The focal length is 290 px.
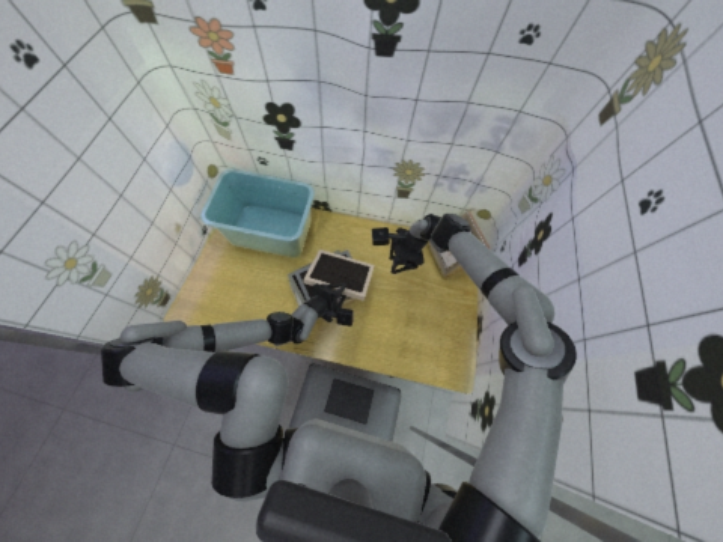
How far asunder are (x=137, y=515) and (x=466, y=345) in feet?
5.41

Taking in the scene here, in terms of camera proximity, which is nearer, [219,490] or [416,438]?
[219,490]

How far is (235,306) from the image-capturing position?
0.96 metres

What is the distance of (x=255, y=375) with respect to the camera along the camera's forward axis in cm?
39.6

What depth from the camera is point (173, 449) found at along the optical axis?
1.42 metres

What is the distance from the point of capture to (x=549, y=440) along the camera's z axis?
333 millimetres

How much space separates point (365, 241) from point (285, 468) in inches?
31.12

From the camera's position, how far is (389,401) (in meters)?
1.37

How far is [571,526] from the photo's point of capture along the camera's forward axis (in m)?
1.40

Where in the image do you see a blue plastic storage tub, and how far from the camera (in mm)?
(271,202), 1062 mm

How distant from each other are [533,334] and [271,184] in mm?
870

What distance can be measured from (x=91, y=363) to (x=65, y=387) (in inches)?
5.84

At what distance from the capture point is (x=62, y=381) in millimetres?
1500

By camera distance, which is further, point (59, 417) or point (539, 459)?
point (59, 417)

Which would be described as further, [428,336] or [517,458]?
[428,336]

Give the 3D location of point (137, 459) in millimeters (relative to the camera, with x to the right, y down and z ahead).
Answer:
(-1076, 910, 1394)

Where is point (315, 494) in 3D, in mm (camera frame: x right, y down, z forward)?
(-43, 211, 276)

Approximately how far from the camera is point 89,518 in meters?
1.30
